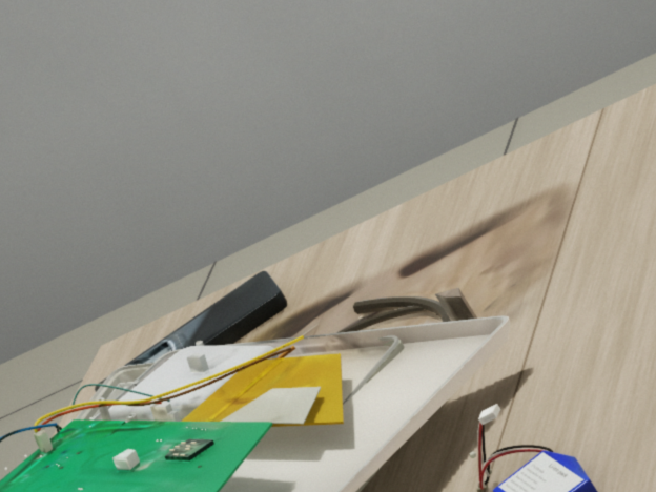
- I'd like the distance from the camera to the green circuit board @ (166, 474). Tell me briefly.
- Roughly 2.21 m.
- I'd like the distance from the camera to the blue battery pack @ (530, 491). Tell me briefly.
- Roughly 2.15 m.
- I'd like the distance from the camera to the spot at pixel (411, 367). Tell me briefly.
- Roughly 2.32 m.
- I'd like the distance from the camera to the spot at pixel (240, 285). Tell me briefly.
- Roughly 2.69 m.
